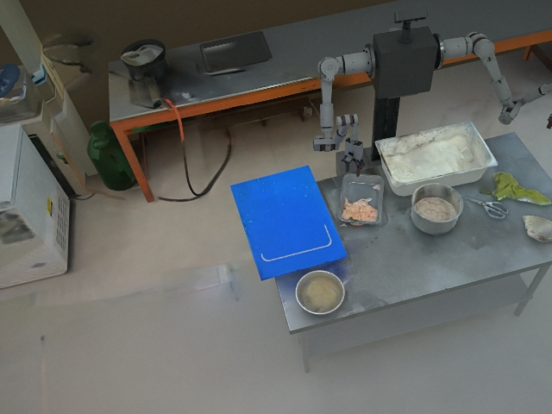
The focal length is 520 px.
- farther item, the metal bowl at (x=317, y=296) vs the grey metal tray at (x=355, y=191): grey metal tray
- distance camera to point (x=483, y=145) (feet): 9
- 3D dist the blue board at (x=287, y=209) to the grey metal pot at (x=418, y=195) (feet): 2
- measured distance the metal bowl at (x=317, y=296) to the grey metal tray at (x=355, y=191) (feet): 2
